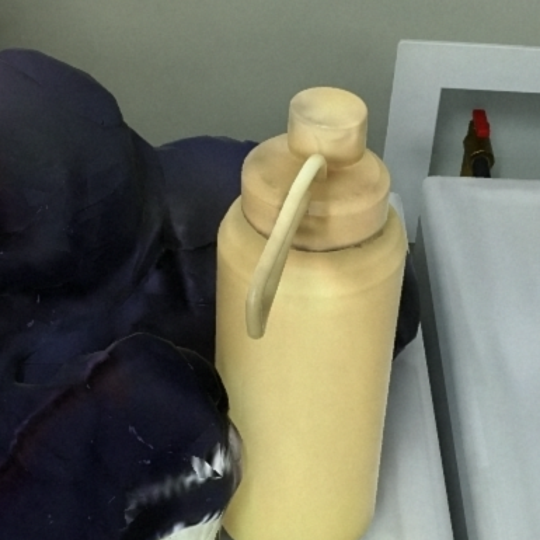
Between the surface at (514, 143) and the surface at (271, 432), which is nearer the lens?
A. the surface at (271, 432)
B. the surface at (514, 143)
A

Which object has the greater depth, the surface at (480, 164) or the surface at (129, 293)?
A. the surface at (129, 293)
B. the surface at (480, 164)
B

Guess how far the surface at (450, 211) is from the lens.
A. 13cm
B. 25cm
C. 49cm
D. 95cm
D

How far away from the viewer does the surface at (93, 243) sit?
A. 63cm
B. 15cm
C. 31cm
A

